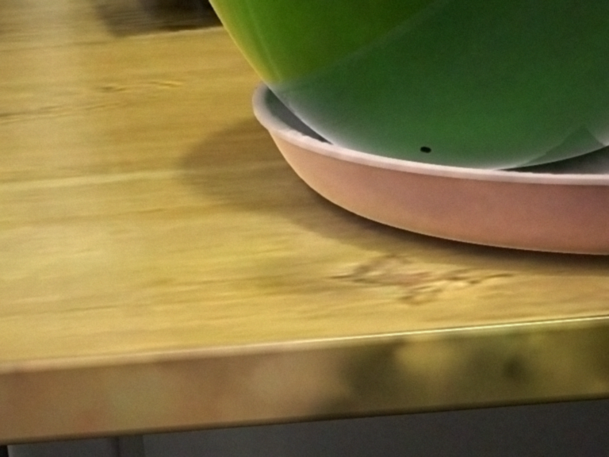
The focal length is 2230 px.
Judging by depth only, is the surface at (277, 157) nearer to the viewer than the surface at (141, 404)? No
what is distance of the surface at (591, 80) to the camera
I need it in cm. 52.6 centimetres
How far is the surface at (141, 404) to the surface at (348, 55)? I need it in cm. 11.1 centimetres
How much is the distance from the surface at (65, 326) to the surface at (591, 80)? I need it in cm. 14.0 centimetres
What's the range from the camera to the surface at (65, 326)? I need it in cm. 47.7 centimetres
How long would a straight line from the surface at (277, 157) to the surface at (120, 254) be? I need it in cm. 9.1 centimetres
From this vantage point, how far off is the surface at (493, 149)? I need it in cm. 54.1 centimetres
